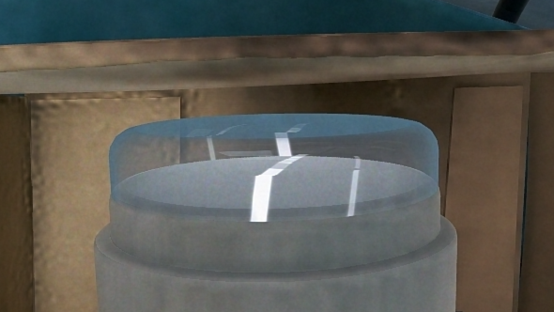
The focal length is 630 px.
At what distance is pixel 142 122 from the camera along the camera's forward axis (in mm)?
266

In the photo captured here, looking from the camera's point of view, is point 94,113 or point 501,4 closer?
point 94,113

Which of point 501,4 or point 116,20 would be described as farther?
point 501,4

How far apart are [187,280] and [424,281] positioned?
0.039 metres

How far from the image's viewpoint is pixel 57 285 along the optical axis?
27.4 cm

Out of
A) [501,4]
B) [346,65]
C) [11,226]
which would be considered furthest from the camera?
[501,4]

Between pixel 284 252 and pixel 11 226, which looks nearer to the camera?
pixel 284 252

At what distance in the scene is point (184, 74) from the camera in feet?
0.525

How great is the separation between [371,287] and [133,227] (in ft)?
0.134

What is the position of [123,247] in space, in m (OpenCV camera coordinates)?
(-0.027, 0.016, 0.110)

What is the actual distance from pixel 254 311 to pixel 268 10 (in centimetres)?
19.4

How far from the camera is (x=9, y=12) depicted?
268 millimetres

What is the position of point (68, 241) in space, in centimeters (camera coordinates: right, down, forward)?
(-9.0, 3.7, 27.2)

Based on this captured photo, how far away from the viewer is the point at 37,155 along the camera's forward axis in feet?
0.878

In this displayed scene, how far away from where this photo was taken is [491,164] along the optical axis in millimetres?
268

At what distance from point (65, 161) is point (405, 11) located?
6.22 inches

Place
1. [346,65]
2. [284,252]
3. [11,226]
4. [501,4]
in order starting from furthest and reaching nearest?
[501,4] → [11,226] → [346,65] → [284,252]

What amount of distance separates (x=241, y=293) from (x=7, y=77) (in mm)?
74

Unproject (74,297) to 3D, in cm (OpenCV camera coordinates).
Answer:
(-8.9, 6.2, 27.5)

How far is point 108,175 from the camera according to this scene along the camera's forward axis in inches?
10.57

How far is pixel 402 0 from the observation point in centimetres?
26.8

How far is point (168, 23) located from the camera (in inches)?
10.58
